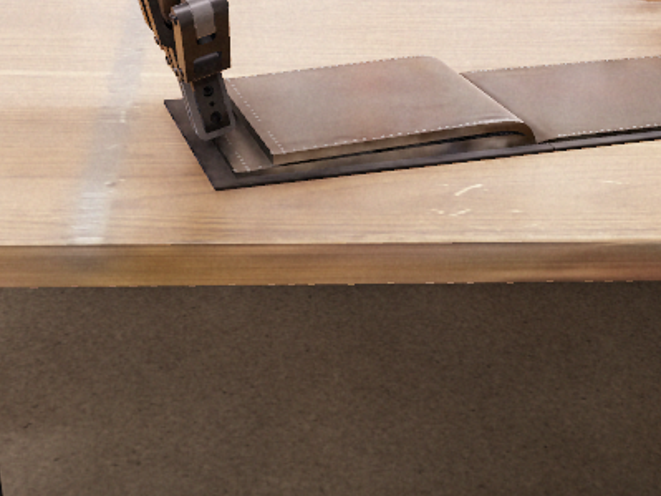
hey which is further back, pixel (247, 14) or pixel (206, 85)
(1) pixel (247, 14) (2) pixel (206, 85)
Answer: (1) pixel (247, 14)
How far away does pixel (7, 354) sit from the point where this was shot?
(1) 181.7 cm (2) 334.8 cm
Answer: (1) 181.7 cm
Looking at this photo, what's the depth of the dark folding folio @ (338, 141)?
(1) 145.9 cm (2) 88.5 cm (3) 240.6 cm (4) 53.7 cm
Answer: (4) 53.7 cm
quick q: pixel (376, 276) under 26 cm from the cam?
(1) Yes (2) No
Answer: (2) No
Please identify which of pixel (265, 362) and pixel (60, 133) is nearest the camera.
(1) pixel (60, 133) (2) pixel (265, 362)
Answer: (1) pixel (60, 133)
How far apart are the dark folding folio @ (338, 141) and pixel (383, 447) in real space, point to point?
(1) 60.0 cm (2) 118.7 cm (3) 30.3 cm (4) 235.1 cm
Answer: (2) 118.7 cm
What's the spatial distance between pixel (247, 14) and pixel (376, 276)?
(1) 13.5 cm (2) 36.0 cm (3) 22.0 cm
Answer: (2) 36.0 cm
